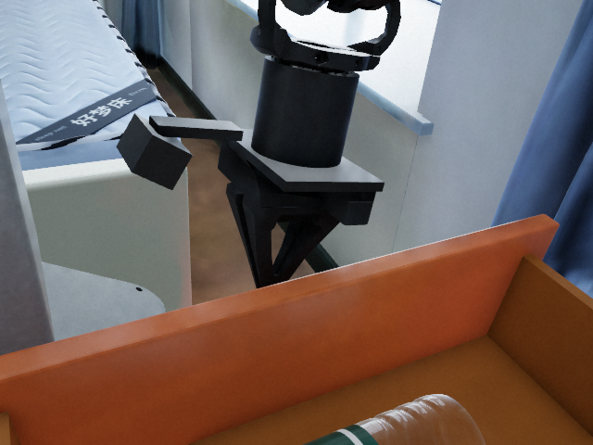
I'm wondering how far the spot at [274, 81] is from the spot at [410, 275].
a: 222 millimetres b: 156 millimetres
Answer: b
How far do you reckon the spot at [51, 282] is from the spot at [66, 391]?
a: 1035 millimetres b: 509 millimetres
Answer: b
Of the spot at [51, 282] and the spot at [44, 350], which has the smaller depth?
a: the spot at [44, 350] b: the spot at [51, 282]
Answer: a
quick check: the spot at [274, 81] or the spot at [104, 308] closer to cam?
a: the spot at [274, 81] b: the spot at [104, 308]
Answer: a
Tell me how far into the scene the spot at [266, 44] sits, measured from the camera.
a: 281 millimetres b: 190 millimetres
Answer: a
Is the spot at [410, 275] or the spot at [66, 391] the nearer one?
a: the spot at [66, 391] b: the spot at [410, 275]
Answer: a
